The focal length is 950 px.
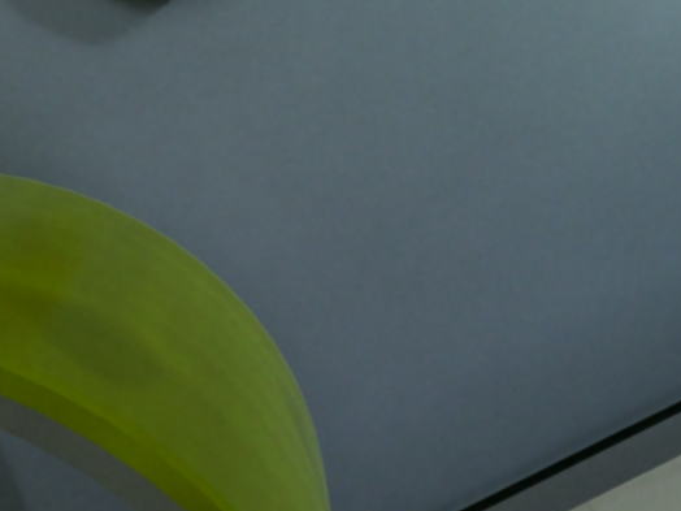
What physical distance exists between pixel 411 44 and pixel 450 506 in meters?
0.084

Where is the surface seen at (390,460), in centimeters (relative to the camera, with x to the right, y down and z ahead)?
(0.9, 3.8, 17.6)

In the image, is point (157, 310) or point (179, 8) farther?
point (179, 8)

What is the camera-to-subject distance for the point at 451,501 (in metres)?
0.178

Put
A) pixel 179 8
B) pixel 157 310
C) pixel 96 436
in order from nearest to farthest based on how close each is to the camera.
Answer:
1. pixel 96 436
2. pixel 157 310
3. pixel 179 8

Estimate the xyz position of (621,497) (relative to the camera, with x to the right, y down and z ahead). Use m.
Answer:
(0.302, 0.260, 1.048)

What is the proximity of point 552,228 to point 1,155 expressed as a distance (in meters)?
0.096

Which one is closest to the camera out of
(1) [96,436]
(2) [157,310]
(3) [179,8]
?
(1) [96,436]

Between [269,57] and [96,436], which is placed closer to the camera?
[96,436]

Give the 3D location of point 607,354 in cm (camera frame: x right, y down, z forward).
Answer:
(4.7, 1.8, 17.3)

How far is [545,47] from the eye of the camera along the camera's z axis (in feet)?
0.525

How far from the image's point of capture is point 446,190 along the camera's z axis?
16.5 centimetres

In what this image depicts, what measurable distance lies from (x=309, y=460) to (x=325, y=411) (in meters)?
0.080

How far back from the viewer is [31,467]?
17.5 centimetres

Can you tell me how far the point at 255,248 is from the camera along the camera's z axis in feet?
0.546

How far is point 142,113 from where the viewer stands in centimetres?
16.0

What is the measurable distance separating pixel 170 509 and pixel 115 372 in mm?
10

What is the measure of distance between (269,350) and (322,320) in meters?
0.067

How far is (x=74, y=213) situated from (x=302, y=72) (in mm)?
74

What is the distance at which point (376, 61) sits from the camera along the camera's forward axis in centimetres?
16.0

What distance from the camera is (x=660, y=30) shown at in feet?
0.525

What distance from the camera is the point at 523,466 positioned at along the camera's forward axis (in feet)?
0.581

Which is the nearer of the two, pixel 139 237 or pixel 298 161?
pixel 139 237
